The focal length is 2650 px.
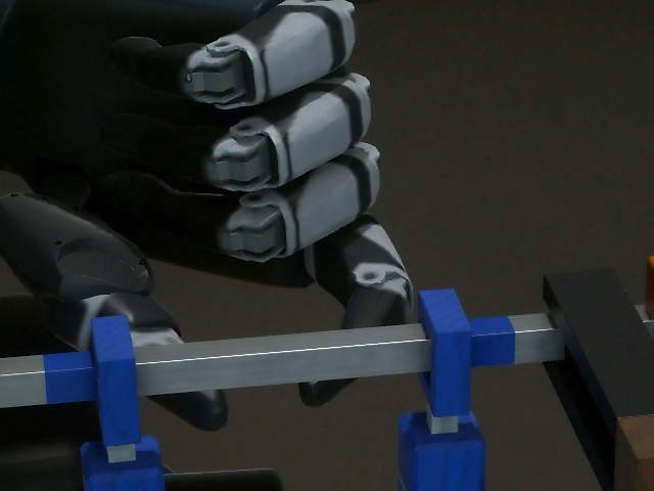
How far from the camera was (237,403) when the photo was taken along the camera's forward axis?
2357 mm

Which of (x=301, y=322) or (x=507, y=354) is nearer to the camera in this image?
(x=507, y=354)

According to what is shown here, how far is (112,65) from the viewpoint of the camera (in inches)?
25.34

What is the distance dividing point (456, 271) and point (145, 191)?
6.385 feet

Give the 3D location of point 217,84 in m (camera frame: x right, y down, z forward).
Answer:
(-0.026, -0.038, 0.618)

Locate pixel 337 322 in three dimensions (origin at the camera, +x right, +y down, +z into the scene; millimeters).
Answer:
(10, 73, 2493)

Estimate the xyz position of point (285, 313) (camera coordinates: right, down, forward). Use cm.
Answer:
(-3.9, 6.4, 251.1)

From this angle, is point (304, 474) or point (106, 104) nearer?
point (106, 104)

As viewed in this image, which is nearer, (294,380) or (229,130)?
(294,380)

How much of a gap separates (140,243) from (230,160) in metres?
0.073

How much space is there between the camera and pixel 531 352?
0.577 metres

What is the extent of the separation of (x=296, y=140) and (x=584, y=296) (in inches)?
3.44

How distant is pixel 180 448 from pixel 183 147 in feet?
5.498

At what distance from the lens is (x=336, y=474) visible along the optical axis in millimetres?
2246

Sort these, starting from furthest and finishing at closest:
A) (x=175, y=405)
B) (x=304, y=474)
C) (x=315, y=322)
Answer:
1. (x=315, y=322)
2. (x=304, y=474)
3. (x=175, y=405)

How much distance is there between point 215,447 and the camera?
228.8 cm

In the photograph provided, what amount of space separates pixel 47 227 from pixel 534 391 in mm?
1753

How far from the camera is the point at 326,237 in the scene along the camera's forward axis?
2.142 feet

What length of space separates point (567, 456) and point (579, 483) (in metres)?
0.044

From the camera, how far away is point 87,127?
67.1 cm

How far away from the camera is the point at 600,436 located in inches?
21.73

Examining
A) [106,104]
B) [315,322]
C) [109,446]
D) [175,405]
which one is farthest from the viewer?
[315,322]

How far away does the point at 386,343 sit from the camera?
57.1 cm
